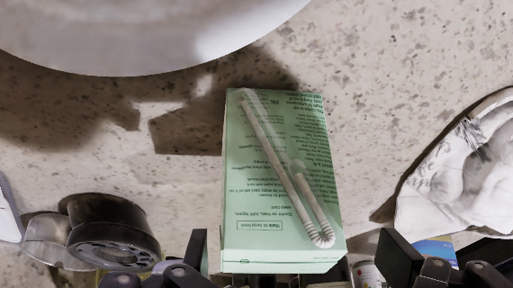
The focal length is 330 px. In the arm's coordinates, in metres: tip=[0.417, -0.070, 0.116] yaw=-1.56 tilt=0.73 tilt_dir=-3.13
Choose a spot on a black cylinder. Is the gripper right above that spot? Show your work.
Black cylinder: pixel (104, 229)
Spot straight below the gripper: (283, 151)
Offset right in the picture ≈ -0.144 m
Offset up in the picture ≈ -0.106 m
Picture right, in the arm's axes = (cos(yaw), sin(yaw)) = (cos(-1.56), sin(-1.56)) = (0.011, -1.000)
Picture up, in the arm's axes = (-sin(yaw), cos(yaw)) = (1.000, 0.011)
Move = offset right · picture right + offset up · picture up = -0.144 · (0.011, -1.000) + (-0.106) · (1.000, 0.011) = (-0.108, 0.143) m
New position = tip + move = (0.417, -0.070) + (-0.108, 0.143) = (0.309, 0.073) m
Length of the move = √((-0.108)² + 0.143²) = 0.179 m
Lined up (within 0.02 m)? 0.179 ≥ 0.02, so no
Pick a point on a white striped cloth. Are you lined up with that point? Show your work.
White striped cloth: pixel (436, 196)
Spot straight below the gripper: (283, 151)
Offset right in the picture ≈ 0.170 m
Offset up in the picture ≈ -0.084 m
Picture right, in the arm's axes = (cos(yaw), sin(yaw)) = (cos(-1.56), sin(-1.56)) = (0.011, -1.000)
Picture up, in the arm's axes = (-sin(yaw), cos(yaw)) = (1.000, 0.011)
Move = offset right · picture right + offset up · picture up = 0.170 · (0.011, -1.000) + (-0.084) · (1.000, 0.011) = (-0.082, -0.171) m
New position = tip + move = (0.417, -0.070) + (-0.082, -0.171) = (0.335, -0.241) m
Length of the move = √((-0.082)² + (-0.171)²) = 0.190 m
Lined up (within 0.02 m)? 0.190 ≥ 0.02, so no
